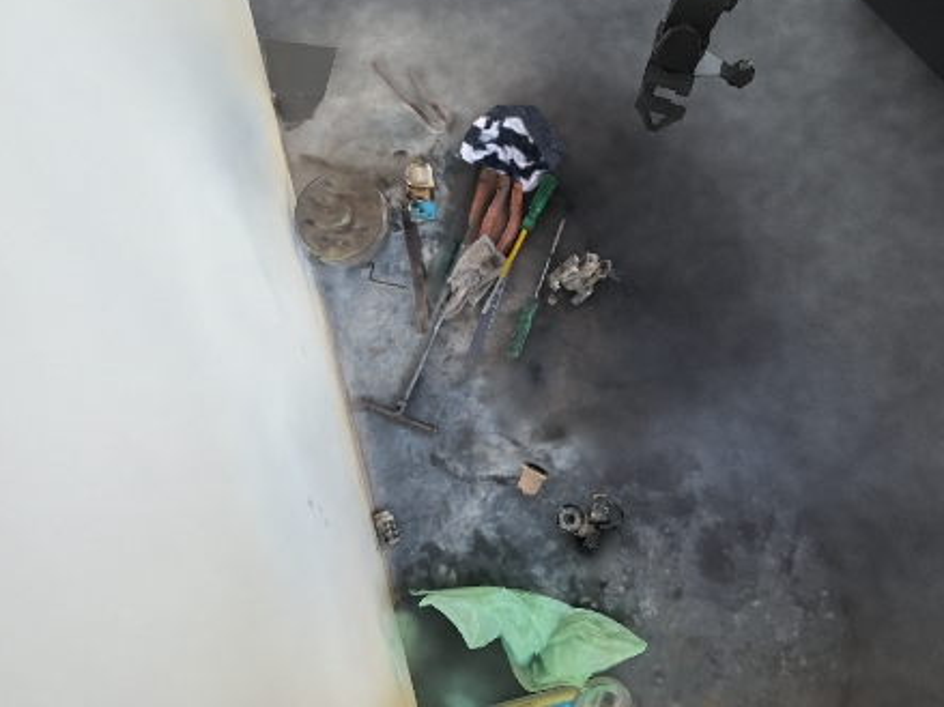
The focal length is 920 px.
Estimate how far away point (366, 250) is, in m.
1.51
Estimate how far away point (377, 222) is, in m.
1.49
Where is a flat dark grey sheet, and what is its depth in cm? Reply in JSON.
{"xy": [293, 69], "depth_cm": 167.1}
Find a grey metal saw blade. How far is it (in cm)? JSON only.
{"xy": [484, 323], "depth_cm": 147.3}
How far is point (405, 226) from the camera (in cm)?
154.6
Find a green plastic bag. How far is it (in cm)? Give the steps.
Pixel: (558, 628)
Edges: (511, 668), (535, 593)
Apparent size = √((535 - 511)² + (668 - 593)²) = 79 px
Actual size ≈ 10.5 cm
Distance = focal length × actual size / apparent size = 920 × 10.5 / 79 = 122.3 cm
